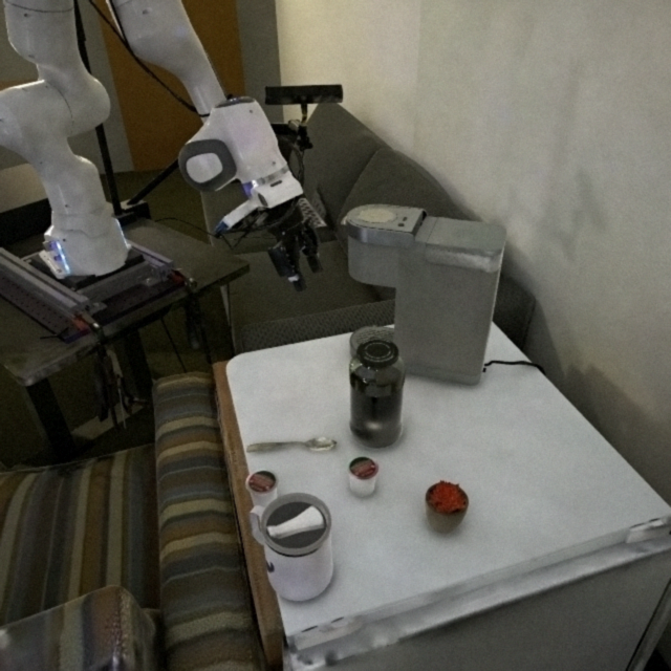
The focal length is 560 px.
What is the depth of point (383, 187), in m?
1.878
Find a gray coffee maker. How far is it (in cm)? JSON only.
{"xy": [439, 321], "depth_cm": 100.9}
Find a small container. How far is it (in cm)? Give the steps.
Position in the image: (450, 515)
Edge pixels: (446, 482), (446, 533)
Span in the image = 533 − 482 = 51 px
Physical span ≈ 7.3 cm
Distance from the camera = focal length × physical span / span in the image = 560 × 7.3 / 51 = 80.2 cm
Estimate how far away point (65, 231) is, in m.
1.181
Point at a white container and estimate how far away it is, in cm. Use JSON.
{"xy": [290, 580], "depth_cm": 70.5}
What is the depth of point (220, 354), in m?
2.304
